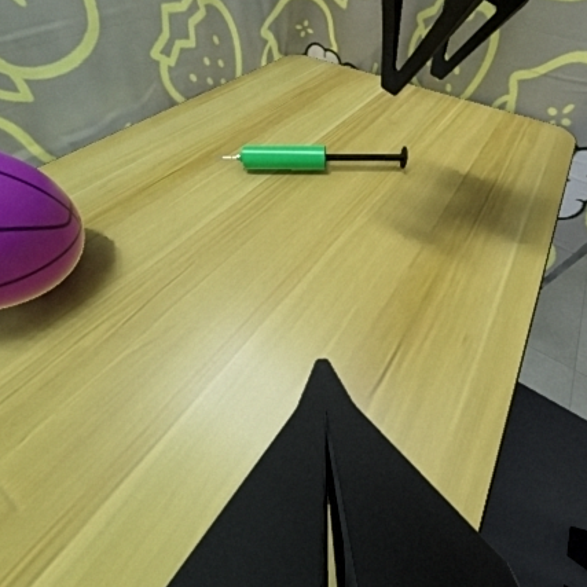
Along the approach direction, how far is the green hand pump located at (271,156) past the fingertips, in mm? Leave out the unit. 306
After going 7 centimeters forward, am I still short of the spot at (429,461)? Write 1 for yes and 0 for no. 0
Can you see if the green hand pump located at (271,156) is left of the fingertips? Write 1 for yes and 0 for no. 1
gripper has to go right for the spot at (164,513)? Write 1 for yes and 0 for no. 0
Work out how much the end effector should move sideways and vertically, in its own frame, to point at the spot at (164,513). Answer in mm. left 100 / down 130
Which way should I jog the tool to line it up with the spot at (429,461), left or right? right
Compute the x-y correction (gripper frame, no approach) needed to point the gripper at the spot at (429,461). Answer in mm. right 75 / down 120
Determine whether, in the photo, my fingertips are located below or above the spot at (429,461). above
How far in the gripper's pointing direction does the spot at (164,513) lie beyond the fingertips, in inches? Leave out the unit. 0.8
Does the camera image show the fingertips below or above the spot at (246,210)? below
